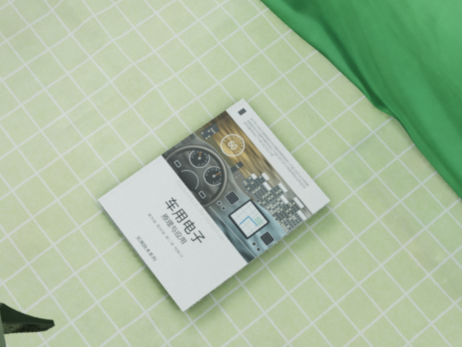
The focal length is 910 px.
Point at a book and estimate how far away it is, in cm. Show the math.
Pixel: (229, 212)
Opposite edges: (140, 256), (285, 147)
Apparent span = sqrt((285 - 140)^2 + (256 - 147)^2) = 181 px
Physical span: about 23.8 cm
Depth = focal length * physical span / apparent span = 910 * 23.8 / 181 = 119.7 cm
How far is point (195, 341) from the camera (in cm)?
113.3
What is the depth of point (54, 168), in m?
1.207
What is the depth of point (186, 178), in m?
1.187
